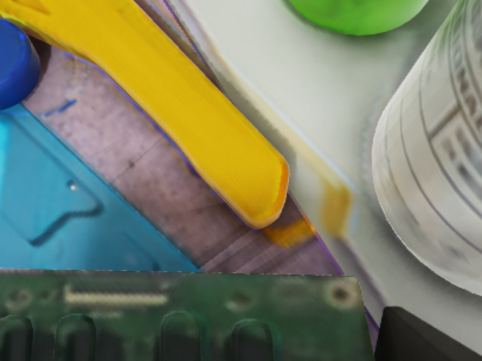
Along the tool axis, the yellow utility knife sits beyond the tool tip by 0.096m.
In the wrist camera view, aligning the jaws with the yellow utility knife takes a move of 0.013m to the left and 0.035m up.
